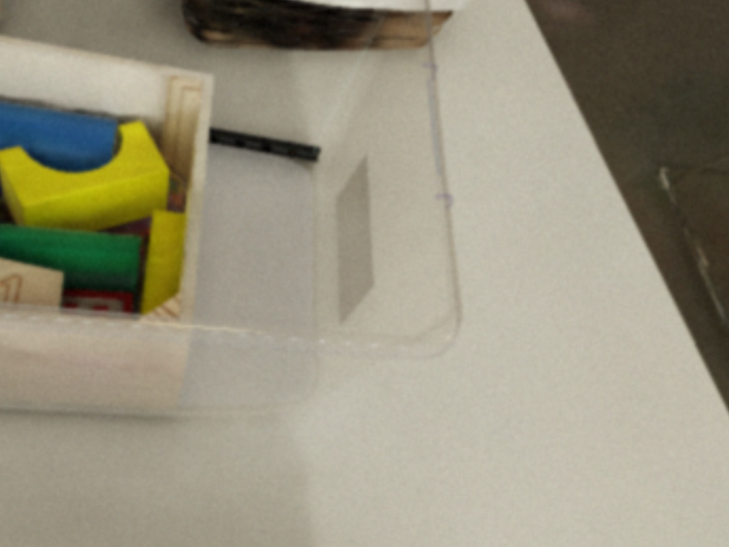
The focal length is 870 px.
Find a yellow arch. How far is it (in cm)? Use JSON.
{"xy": [104, 197], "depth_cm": 36.5}
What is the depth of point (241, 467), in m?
0.36
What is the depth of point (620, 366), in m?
0.46
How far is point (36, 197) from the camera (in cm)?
34.6
